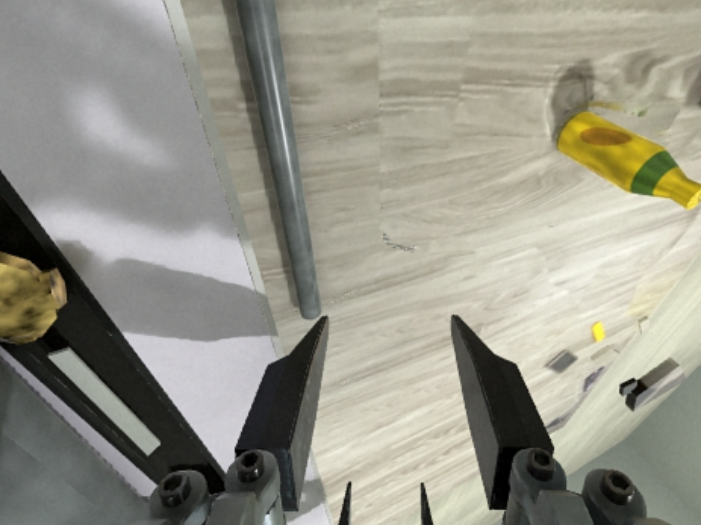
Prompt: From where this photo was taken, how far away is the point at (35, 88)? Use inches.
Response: about 2.7 inches

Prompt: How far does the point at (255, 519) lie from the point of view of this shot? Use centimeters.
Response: about 7.5 centimeters

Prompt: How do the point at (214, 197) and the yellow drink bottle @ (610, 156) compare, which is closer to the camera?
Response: the point at (214, 197)

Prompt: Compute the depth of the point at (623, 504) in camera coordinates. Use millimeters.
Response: about 71 millimeters

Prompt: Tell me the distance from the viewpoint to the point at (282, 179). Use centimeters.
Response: about 34.5 centimeters

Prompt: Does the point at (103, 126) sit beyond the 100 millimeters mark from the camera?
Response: no

